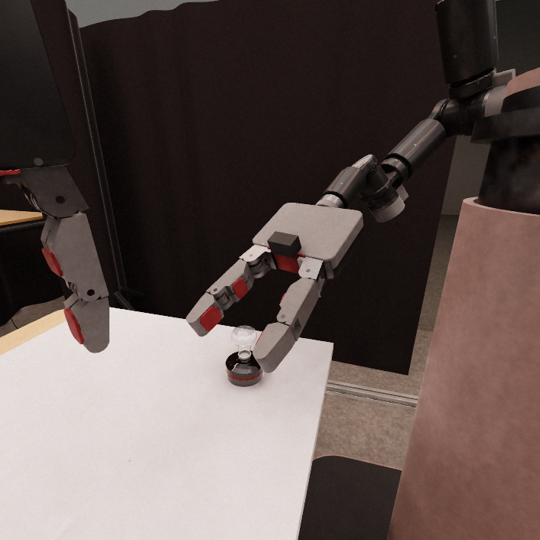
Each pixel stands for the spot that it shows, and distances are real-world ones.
measured distance the point at (149, 509) to the point at (471, 58):
76 cm
closer: the black round stamp at (244, 339) or the point at (52, 161):
the point at (52, 161)
distance from camera to the point at (509, 164):
20 cm
the point at (37, 502) distance from lens:
25 cm
